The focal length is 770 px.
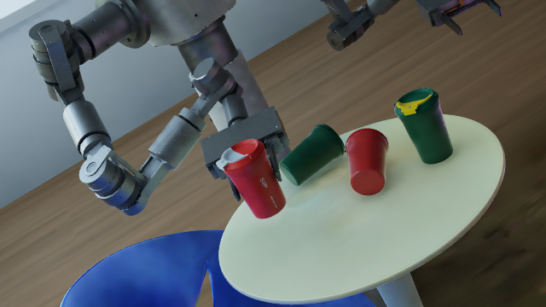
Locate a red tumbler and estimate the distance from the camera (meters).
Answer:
(267,202), 1.399 meters

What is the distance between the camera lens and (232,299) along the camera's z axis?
70.01 inches

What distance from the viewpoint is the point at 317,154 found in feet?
5.41

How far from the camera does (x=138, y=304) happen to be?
163.3cm

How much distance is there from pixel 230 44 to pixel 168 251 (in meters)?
0.61

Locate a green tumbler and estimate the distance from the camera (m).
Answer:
(429, 127), 1.458 m

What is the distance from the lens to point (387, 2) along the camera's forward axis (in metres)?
2.11

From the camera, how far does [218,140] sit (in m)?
1.52

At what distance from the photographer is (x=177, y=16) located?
6.169 feet

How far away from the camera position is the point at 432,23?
72.41 inches

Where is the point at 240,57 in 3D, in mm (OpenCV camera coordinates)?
(-88, -256, 2041)

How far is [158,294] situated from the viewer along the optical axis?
66.43 inches

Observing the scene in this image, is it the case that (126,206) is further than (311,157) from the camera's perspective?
No

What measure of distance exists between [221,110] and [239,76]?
0.344 feet

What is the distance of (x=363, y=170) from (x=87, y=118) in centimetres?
61.0

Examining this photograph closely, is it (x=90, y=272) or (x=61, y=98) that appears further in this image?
(x=61, y=98)

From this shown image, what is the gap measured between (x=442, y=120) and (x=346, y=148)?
21.0 centimetres

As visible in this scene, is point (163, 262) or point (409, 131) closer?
point (409, 131)

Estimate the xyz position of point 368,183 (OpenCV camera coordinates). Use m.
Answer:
(0.185, 0.059, 1.488)
